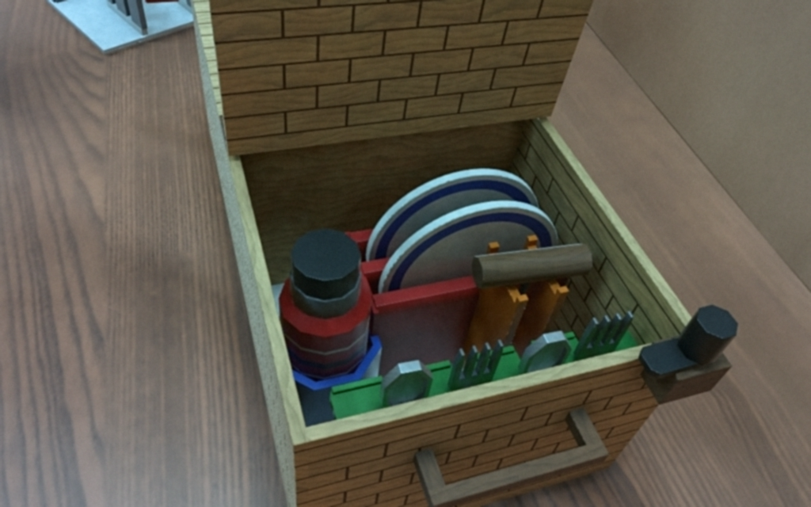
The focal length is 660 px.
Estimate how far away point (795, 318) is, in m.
0.493
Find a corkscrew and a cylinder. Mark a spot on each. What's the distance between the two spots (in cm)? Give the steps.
Corkscrew: at (546, 259), depth ≈ 33.3 cm
Cylinder: at (325, 272), depth ≈ 30.5 cm
Gap in the image plane ≈ 10.8 cm
Depth gap = 33.3 - 30.5 = 2.8 cm
Distance = sqrt(gap in the image plane^2 + depth gap^2) = sqrt(10.8^2 + 2.8^2) = 11.2 cm
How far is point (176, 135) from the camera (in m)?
0.557
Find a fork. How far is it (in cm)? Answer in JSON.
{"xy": [483, 376], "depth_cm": 30.7}
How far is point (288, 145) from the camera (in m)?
0.346
